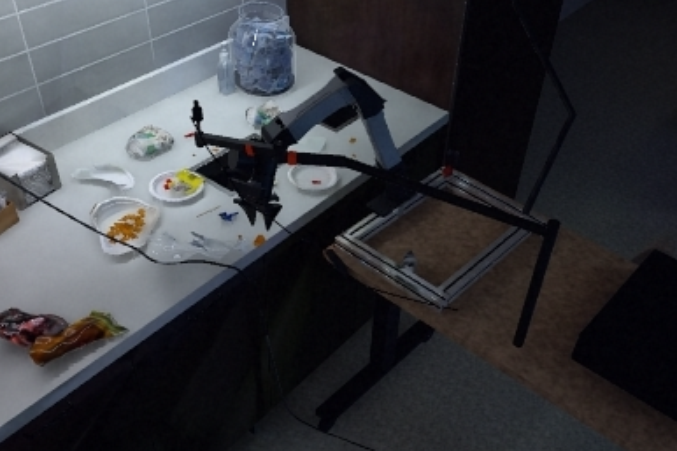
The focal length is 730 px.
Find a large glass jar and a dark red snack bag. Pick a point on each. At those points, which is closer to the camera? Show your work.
Large glass jar: at (256, 39), depth ≈ 237.9 cm
Dark red snack bag: at (9, 325), depth ≈ 161.6 cm
Compare the depths: 161.6 < 237.9
Answer: dark red snack bag
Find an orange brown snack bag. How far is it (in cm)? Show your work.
Location: (107, 329)
Edges: (28, 354), (114, 319)
Size in the image = √((114 − 28)² + (354 − 319)²) = 93 px
Real size ≈ 20.3 cm
Distance = focal length × real size ÷ size in the image = 730 × 20.3 ÷ 93 = 159.3 cm
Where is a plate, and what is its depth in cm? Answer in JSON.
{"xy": [116, 207], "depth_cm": 198.9}
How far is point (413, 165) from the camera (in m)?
2.573
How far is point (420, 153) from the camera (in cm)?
257.4
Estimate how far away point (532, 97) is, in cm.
324.8
